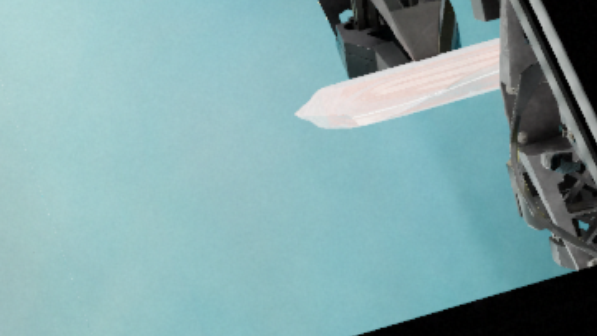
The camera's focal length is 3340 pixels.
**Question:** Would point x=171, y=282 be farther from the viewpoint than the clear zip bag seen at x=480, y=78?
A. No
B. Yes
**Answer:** B

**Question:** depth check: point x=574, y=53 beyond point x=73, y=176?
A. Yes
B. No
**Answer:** B

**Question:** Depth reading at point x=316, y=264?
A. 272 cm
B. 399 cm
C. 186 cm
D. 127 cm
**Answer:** C

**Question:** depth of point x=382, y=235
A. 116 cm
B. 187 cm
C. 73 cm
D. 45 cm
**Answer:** B

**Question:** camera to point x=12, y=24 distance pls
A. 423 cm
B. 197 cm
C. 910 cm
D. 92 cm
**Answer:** B

